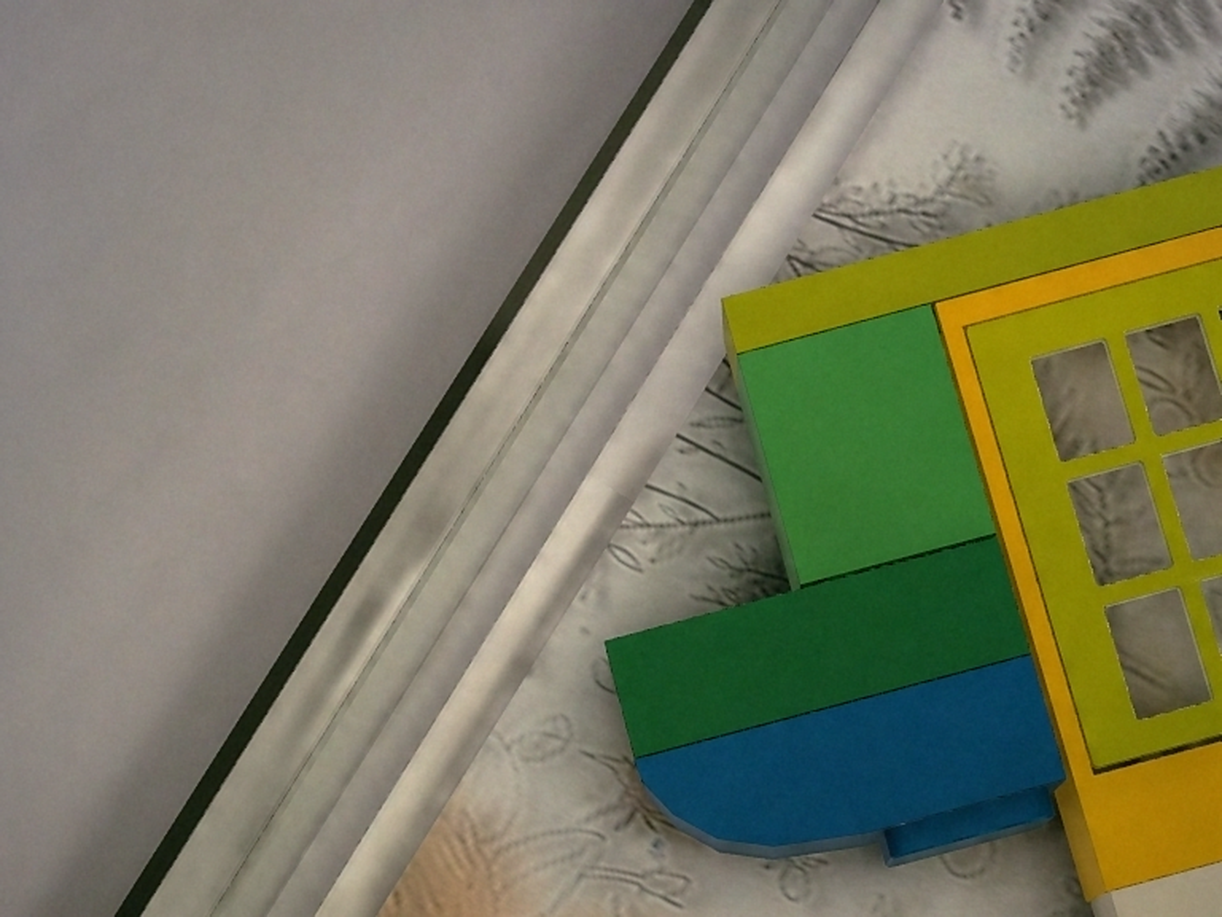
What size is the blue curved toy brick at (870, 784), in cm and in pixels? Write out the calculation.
Real span ≈ 6.0 cm
Edge pixels: (685, 834), (1054, 736)
Span in pixels = sqrt((1054 - 685)^2 + (834 - 736)^2) = 382 px
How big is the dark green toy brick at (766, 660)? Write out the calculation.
Real span ≈ 6.4 cm
Edge pixels: (618, 700), (1014, 595)
Span in pixels = sqrt((1014 - 618)^2 + (700 - 595)^2) = 410 px
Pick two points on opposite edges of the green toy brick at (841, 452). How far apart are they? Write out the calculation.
Real span ≈ 3.3 cm
Edge pixels: (760, 474), (963, 419)
Span in pixels = sqrt((963 - 760)^2 + (474 - 419)^2) = 210 px
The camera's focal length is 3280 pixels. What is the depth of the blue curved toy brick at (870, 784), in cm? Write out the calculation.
Depth = focal length * real span / span in pixels = 3280 * 6.0 / 382 = 51.5 cm
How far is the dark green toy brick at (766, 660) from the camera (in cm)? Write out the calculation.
Depth = focal length * real span / span in pixels = 3280 * 6.4 / 410 = 51.2 cm
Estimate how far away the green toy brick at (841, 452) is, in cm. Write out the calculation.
Depth = focal length * real span / span in pixels = 3280 * 3.3 / 210 = 51.5 cm
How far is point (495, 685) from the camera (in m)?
0.556
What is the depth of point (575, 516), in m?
0.561
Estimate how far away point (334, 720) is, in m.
0.595
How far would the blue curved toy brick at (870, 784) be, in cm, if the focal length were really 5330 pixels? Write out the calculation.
Depth = focal length * real span / span in pixels = 5330 * 6.0 / 382 = 83.7 cm
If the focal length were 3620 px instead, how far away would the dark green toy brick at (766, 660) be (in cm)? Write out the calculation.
Depth = focal length * real span / span in pixels = 3620 * 6.4 / 410 = 56.5 cm
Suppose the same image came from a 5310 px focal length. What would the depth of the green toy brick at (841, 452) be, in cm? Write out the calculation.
Depth = focal length * real span / span in pixels = 5310 * 3.3 / 210 = 83.4 cm
